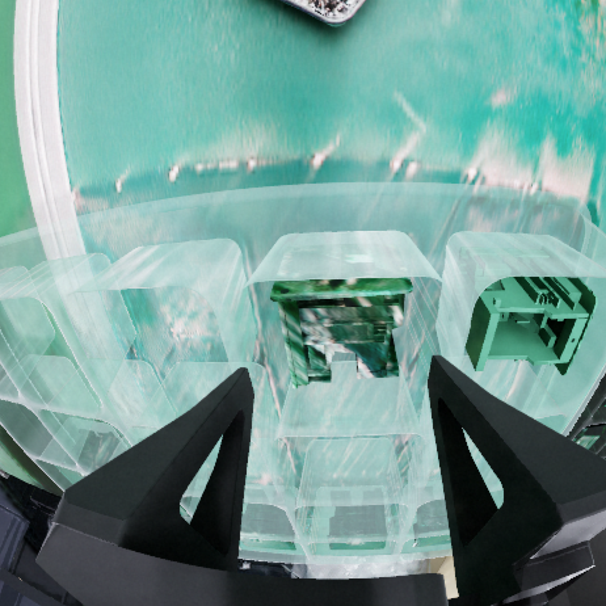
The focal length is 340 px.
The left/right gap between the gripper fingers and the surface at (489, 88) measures 74mm right.
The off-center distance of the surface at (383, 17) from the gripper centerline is 21mm right.
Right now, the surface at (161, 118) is 153mm from the gripper tips.
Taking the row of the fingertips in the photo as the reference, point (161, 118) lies above it.
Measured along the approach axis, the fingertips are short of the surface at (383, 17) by 85mm.
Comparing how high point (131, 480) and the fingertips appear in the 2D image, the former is lower.
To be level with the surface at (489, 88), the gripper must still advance 85mm.
